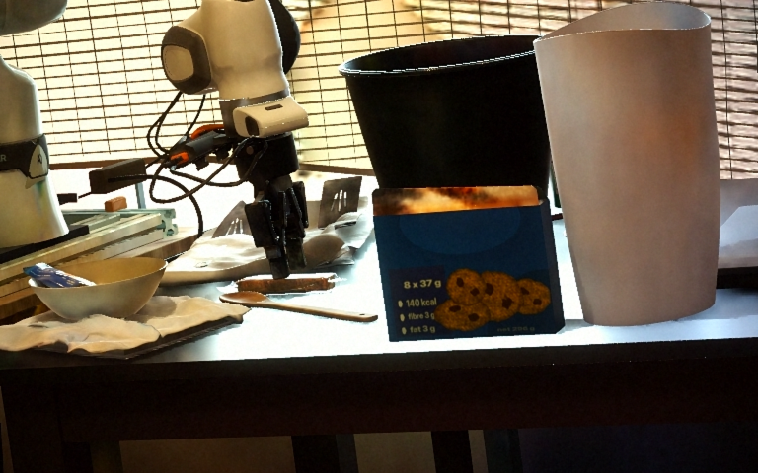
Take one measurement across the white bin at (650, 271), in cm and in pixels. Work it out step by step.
Actual size ≈ 17.9 cm
Opposite edges: (555, 178), (719, 151)
Size in pixels = √((719 - 555)² + (178 - 151)²) = 166 px
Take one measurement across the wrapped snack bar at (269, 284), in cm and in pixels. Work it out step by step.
Actual size ≈ 14.5 cm
Opposite edges: (226, 286), (340, 282)
Size in pixels = √((340 - 226)² + (286 - 282)²) = 114 px
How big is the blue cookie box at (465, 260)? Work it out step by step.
Actual size ≈ 20.0 cm
Opposite edges: (379, 265), (556, 256)
Size in pixels = √((556 - 379)² + (265 - 256)²) = 177 px
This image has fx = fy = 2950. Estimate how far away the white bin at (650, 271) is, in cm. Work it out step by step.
Distance from the camera = focal length · actual size / size in pixels = 2950 · 17.9 / 166 = 318.1 cm
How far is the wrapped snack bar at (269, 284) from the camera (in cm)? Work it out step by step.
Distance from the camera = focal length · actual size / size in pixels = 2950 · 14.5 / 114 = 375.2 cm
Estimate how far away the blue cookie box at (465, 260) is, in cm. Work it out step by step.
Distance from the camera = focal length · actual size / size in pixels = 2950 · 20.0 / 177 = 333.3 cm
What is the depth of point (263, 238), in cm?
357.5
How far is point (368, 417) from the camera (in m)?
3.34
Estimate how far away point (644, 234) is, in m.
3.17
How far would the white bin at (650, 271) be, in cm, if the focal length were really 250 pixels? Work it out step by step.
Distance from the camera = focal length · actual size / size in pixels = 250 · 17.9 / 166 = 27.0 cm
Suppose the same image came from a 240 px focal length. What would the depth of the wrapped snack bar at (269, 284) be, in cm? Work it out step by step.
Distance from the camera = focal length · actual size / size in pixels = 240 · 14.5 / 114 = 30.5 cm
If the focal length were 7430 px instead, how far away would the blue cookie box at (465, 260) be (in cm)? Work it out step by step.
Distance from the camera = focal length · actual size / size in pixels = 7430 · 20.0 / 177 = 839.5 cm
